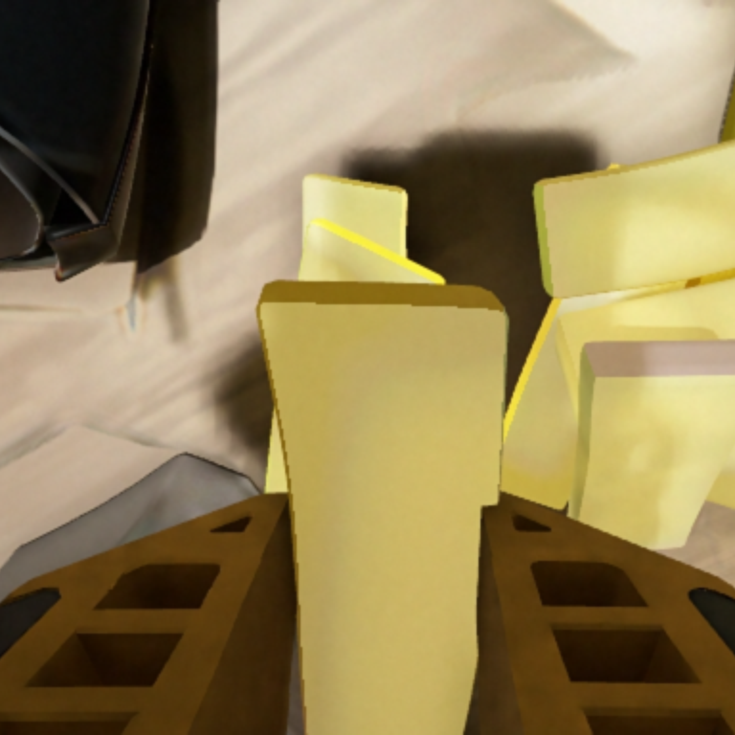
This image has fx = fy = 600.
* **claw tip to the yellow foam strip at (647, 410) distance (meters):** 0.05
